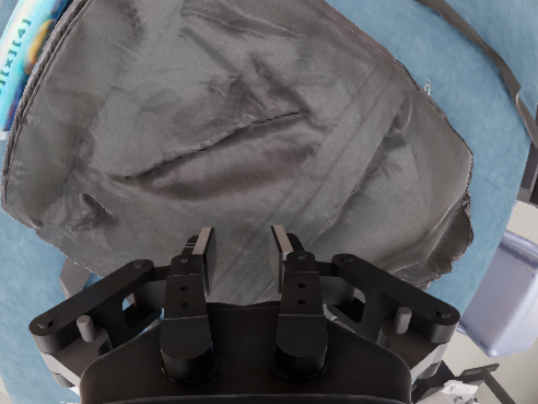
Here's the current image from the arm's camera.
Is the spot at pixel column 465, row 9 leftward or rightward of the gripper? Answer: right
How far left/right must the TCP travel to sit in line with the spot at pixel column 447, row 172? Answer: 17.7 cm right
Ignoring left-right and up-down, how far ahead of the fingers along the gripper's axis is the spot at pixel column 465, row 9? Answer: 10.1 cm
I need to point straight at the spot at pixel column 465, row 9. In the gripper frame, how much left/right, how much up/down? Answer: 25.8 cm right / 21.4 cm up
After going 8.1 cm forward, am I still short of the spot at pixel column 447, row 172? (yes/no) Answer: no
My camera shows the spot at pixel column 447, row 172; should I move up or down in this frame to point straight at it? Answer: up
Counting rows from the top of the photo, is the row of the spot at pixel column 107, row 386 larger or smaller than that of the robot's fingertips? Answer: larger
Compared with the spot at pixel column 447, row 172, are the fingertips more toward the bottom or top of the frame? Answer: bottom
